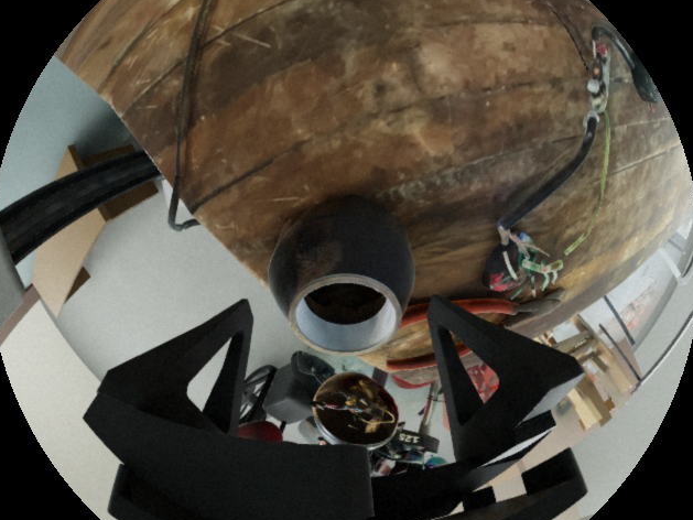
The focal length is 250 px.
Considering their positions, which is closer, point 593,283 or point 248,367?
point 593,283

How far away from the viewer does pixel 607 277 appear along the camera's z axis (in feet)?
0.563

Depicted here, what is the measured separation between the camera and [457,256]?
15.2 centimetres

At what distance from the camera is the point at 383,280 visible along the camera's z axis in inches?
3.98

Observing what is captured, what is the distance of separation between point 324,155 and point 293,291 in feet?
0.229

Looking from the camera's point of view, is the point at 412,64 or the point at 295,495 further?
the point at 412,64

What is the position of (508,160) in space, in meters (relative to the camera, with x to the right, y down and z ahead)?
(0.098, -0.060, 0.118)

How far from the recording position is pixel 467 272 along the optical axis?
0.159 m

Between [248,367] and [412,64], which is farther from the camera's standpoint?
[248,367]

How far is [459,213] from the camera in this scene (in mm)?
136

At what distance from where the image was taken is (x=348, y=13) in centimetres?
7.8

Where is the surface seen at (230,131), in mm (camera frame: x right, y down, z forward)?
(-61, -68, 108)

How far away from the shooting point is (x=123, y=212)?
0.728 m

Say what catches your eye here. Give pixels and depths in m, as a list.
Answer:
- dark cable (176, 187): 0.115 m
- orange handled pliers (507, 307): 0.164 m
- black tape roll (335, 239): 0.104 m

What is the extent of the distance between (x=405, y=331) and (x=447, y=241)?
0.081 metres

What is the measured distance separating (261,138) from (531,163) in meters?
0.163

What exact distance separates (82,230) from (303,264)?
1134 mm

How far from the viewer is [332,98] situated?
0.103 m
